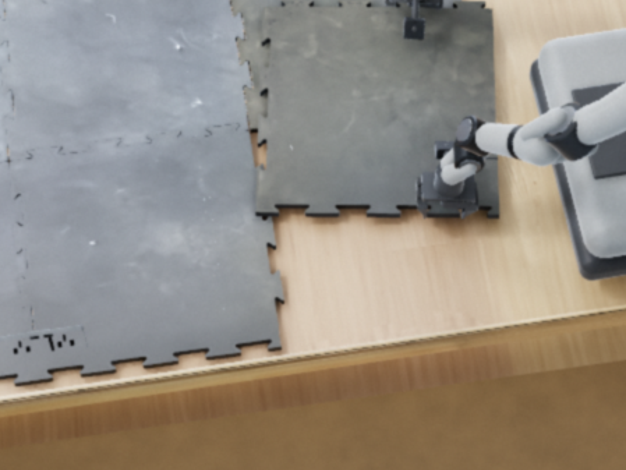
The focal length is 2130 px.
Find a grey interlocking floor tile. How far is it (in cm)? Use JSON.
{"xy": [113, 48], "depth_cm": 435.5}
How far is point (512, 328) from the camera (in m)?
4.03
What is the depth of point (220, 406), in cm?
400.5
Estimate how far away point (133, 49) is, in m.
4.36
